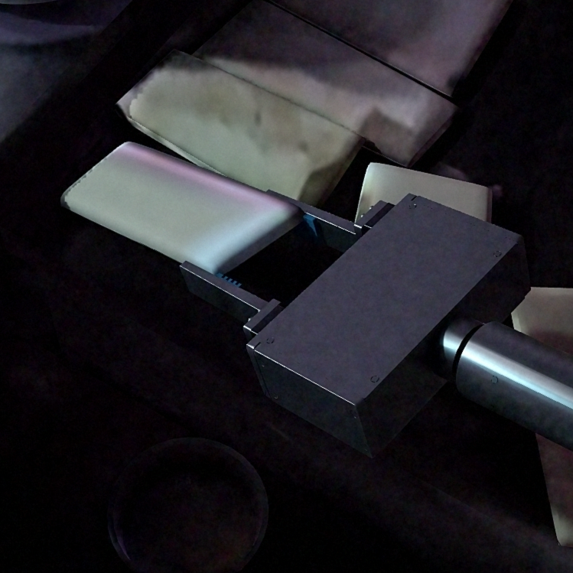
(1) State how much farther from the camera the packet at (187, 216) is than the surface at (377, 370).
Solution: Approximately 141 millimetres
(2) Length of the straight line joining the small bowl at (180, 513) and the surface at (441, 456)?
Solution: Approximately 208 millimetres
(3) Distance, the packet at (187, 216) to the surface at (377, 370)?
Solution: Approximately 199 millimetres
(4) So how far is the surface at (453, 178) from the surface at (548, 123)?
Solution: Approximately 93 millimetres
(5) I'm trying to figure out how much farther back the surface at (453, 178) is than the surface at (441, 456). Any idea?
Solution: Approximately 116 millimetres
